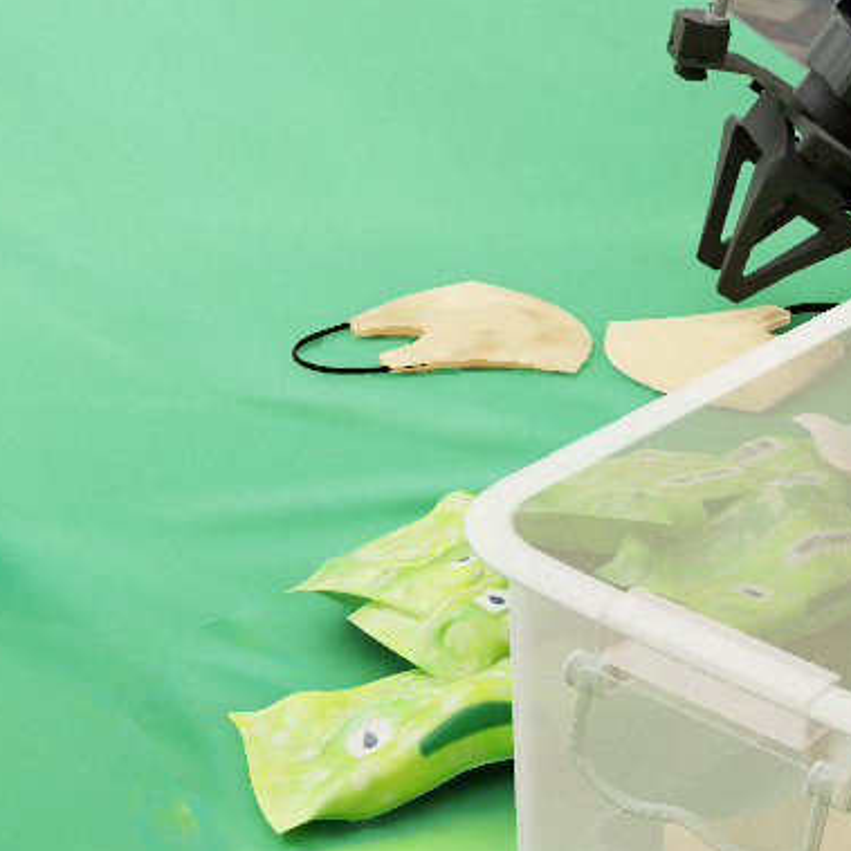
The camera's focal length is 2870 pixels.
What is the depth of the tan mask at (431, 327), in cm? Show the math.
Physical span ≈ 13.4 cm
Opposite edges: (325, 328), (583, 326)
Apparent span = √((583 - 325)² + (328 - 326)²) = 258 px
Depth = focal length × physical span / apparent span = 2870 × 13.4 / 258 = 149.1 cm
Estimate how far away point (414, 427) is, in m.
1.39
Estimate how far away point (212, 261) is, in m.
1.54
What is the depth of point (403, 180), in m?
1.67
